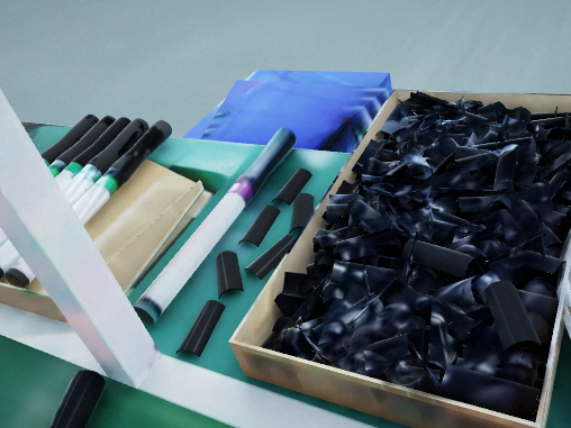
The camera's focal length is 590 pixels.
**Question:** Estimate how far the battery cover near column 233, row 281 lies from the wand near column 275, row 153 in the physical scene.
(A) 146 mm
(B) 453 mm
(C) 213 mm
(D) 311 mm
**Answer:** C

**Question:** How far from the camera would you say the battery cover near column 233, row 281 is?
(A) 611 mm
(B) 1191 mm
(C) 2323 mm
**Answer:** A

**Question:** Which lies at a shorter distance from the camera: the wand near column 275, row 153 or the point at column 563, row 397?
(A) the point at column 563, row 397
(B) the wand near column 275, row 153
**Answer:** A

**Question:** At what distance from the camera does the point at column 450, row 85 appear?
(A) 4816 mm
(B) 9806 mm
(C) 2365 mm
(D) 1162 mm
**Answer:** C

**Question:** What depth does the camera see the point at column 306, row 115 at?
(A) 3635 mm
(B) 1810 mm
(C) 901 mm
(D) 7301 mm
**Answer:** C

